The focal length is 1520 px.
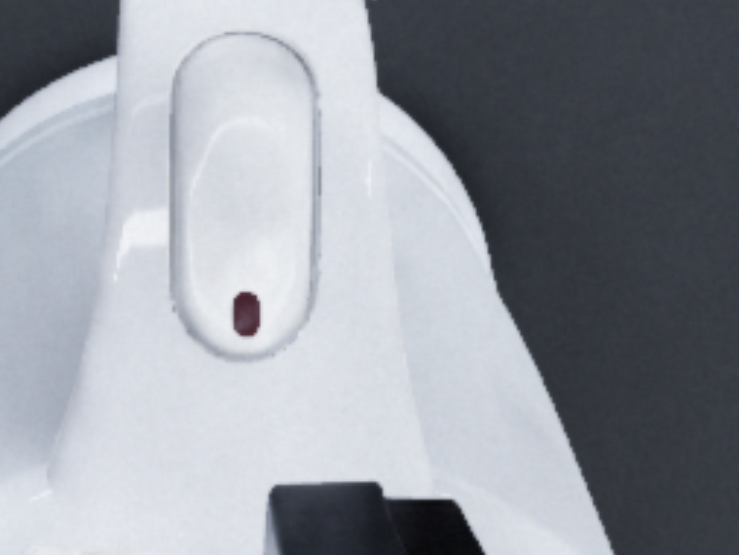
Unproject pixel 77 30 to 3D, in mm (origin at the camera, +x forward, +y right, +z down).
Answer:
(336, -65, -55)

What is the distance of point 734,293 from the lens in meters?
0.382

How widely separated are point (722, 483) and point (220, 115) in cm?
26.3

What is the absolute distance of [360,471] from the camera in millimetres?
183

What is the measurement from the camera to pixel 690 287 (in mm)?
380

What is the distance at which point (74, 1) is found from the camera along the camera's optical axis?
333mm

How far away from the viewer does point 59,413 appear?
0.630 ft

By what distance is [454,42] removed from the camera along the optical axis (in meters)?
0.349

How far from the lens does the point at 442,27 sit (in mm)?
347

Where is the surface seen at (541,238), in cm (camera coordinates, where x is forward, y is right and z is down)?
(37.0, 4.0, -0.9)

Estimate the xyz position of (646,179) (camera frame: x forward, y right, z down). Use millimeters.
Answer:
(368, 64, -23)

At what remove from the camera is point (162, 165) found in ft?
0.571

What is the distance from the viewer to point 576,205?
368mm
